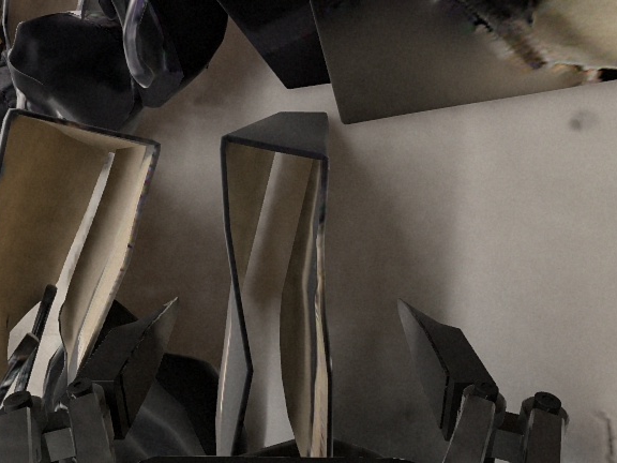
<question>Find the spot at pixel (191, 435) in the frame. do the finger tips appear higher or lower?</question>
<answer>higher</answer>
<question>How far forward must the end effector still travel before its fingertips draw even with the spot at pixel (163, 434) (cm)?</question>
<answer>6.7</answer>
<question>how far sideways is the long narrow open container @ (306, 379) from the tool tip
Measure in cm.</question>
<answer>right: 0.8</answer>
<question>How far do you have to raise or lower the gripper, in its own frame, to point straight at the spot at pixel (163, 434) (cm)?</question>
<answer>down: 14.0</answer>
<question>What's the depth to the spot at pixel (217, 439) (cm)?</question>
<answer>21.2</answer>
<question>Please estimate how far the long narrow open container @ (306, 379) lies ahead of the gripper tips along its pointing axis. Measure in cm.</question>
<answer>0.7</answer>
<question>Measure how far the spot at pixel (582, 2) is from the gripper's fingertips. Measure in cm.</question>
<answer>23.3</answer>
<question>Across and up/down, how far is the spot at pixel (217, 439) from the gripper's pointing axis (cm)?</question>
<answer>left: 3.6, down: 8.3</answer>
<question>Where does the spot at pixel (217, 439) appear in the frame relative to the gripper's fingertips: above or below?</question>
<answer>below</answer>
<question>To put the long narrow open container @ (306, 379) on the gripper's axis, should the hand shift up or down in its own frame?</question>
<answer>down</answer>
